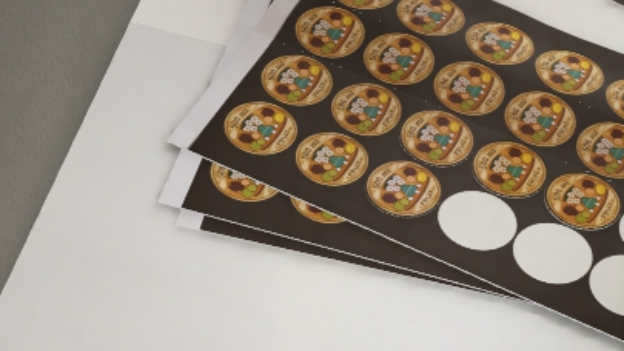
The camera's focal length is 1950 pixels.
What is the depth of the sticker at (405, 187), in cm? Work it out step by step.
True span ≈ 6.2 cm
Endpoints: (365, 187), (441, 187)
Span in the image = 441 - 365 = 76 px
Depth = focal length * true span / span in the image = 1950 * 6.2 / 76 = 159.1 cm
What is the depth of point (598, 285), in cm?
152.6
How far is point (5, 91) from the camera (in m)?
1.33
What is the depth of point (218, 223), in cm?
152.6
